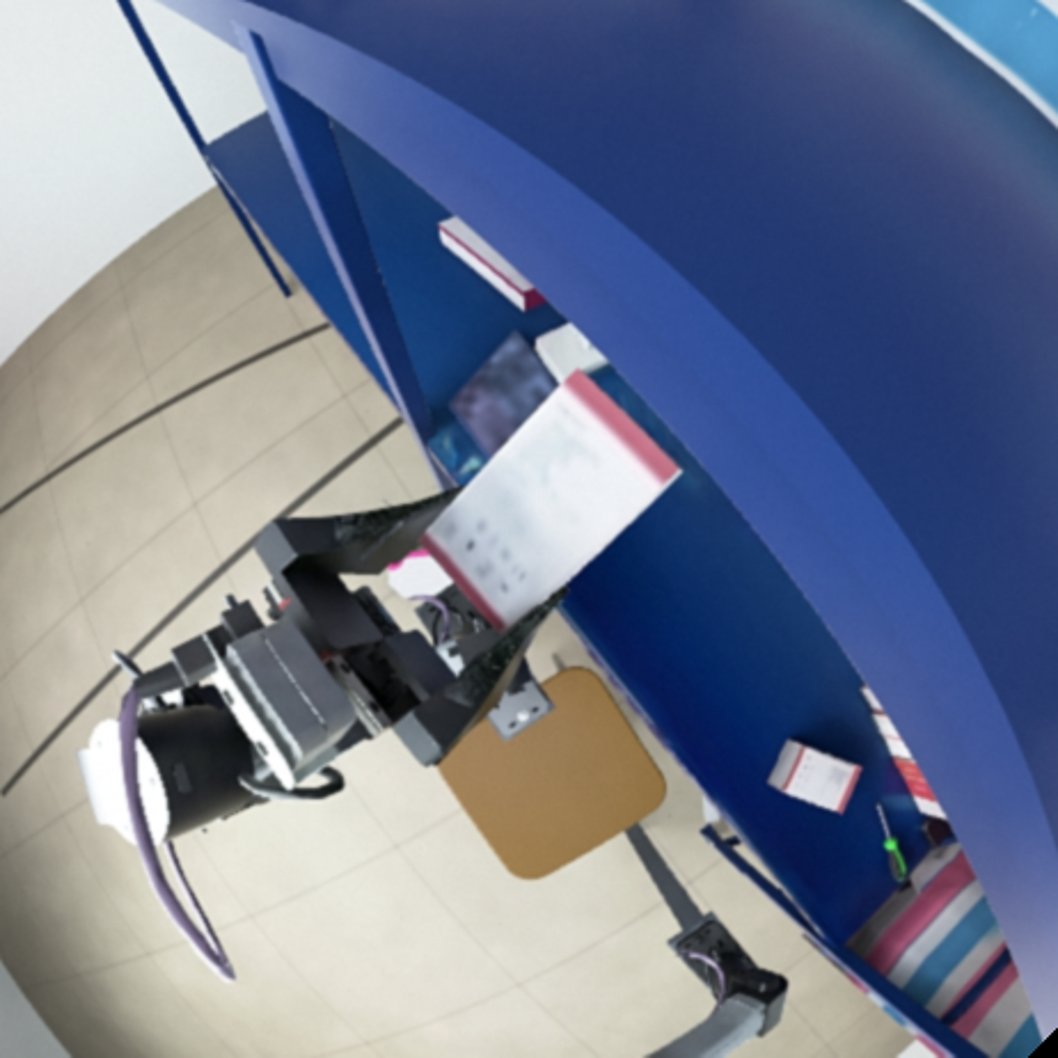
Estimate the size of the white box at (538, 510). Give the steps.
True size ≈ 12.2 cm
Opposite edges: (460, 589), (631, 418)
Apparent size = √((631 − 460)² + (589 − 418)²) = 242 px
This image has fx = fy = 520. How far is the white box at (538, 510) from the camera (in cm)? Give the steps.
Distance from the camera = focal length × true size / apparent size = 520 × 12.2 / 242 = 26.2 cm
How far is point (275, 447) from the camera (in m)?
1.51
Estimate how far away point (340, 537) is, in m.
0.23
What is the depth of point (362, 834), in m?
1.23
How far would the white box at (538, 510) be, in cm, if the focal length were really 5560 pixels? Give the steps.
Distance from the camera = focal length × true size / apparent size = 5560 × 12.2 / 242 = 280.3 cm
